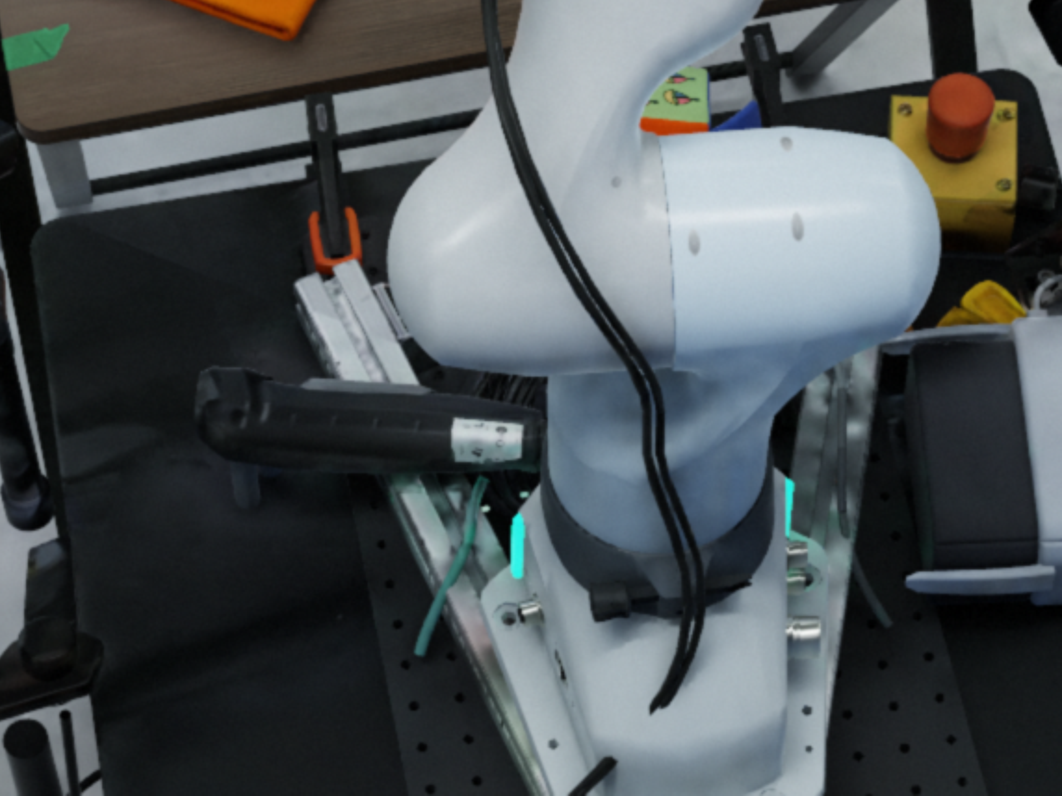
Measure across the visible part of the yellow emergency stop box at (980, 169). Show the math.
Real size: about 10.2 cm
Edges: (937, 80), (1011, 233)
Size in the image = sqrt((1011 - 937)^2 + (233 - 80)^2) = 170 px
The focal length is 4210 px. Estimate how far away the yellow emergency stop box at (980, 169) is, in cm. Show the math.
Distance from the camera = focal length * real size / size in the image = 4210 * 10.2 / 170 = 252.6 cm
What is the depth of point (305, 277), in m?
2.372
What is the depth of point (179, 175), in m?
3.274
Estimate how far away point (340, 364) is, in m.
2.342
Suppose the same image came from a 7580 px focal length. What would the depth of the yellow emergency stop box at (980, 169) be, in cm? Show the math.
Distance from the camera = focal length * real size / size in the image = 7580 * 10.2 / 170 = 454.8 cm
